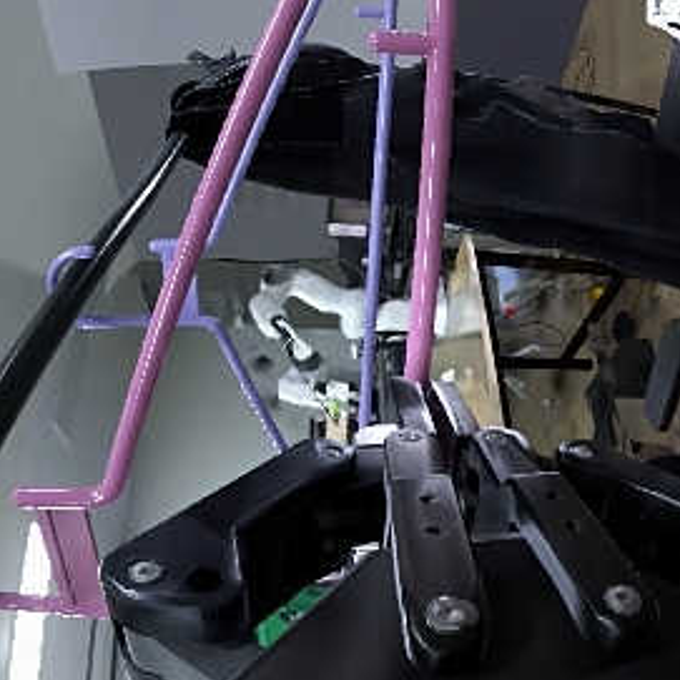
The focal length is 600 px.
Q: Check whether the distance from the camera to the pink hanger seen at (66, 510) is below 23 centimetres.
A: yes
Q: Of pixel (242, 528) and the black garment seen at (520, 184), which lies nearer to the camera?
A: pixel (242, 528)
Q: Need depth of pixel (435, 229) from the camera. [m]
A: 0.151
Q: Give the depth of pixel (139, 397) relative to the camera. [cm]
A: 16.0
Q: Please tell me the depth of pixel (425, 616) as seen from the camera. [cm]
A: 7.1
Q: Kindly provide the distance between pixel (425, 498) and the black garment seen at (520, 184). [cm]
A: 60.1
